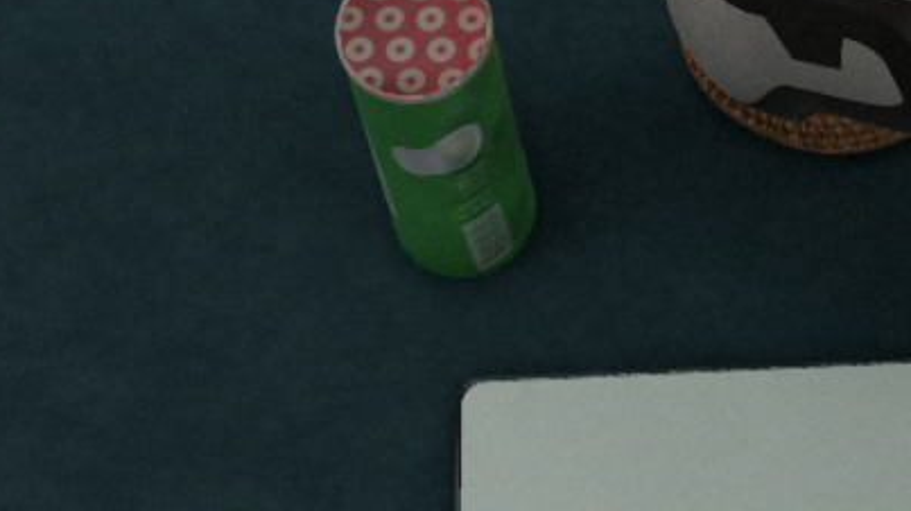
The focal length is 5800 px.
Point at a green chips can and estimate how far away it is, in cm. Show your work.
Location: (487, 209)
Opposite edges: (382, 185), (521, 146)
Size in pixels = √((521 − 382)² + (185 − 146)²) = 144 px
Actual size ≈ 6.6 cm
Distance from the camera = focal length × actual size / size in pixels = 5800 × 6.6 / 144 = 265.8 cm
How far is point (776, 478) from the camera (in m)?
2.639
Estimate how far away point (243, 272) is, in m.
2.737
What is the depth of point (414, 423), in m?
2.690
